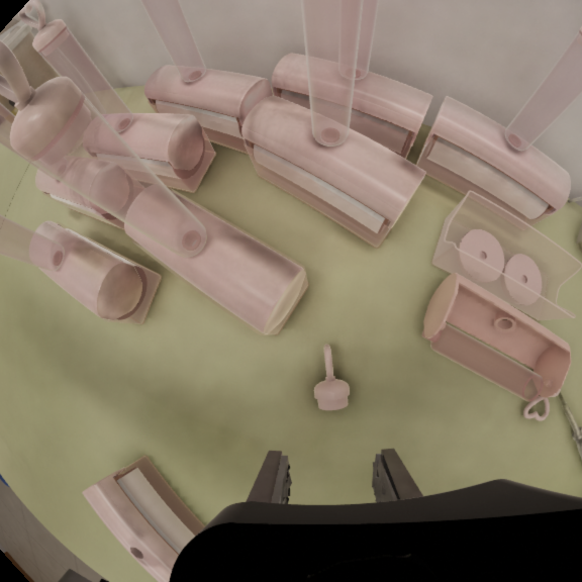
Q: Fingertips to the pink cylinder located at (x=510, y=179), what's the distance?
(1) 210 millimetres (2) 110 millimetres (3) 400 millimetres (4) 763 millimetres
A: (1)
Q: tcp to the spot at (x=303, y=148) along the approach axis, how far
(1) 111 millimetres (2) 25 millimetres (3) 68 millimetres (4) 41 millimetres
A: (3)
Q: On which side, left or right, of the fingers is the spot at (x=489, y=167)?
(1) left (2) right
A: (2)
Q: Checking alignment with the spot at (x=303, y=148): does the arm go left or right?
(1) left (2) right
A: (1)
Q: distance left right from fingers to the spot at (x=541, y=346)?
(1) 170 millimetres left (2) 170 millimetres right
A: (2)
Q: In the gripper frame, how far must I translate up or down so I'm aligned with the spot at (x=303, y=148)?
(1) 139 millimetres up (2) 139 millimetres down
A: (1)
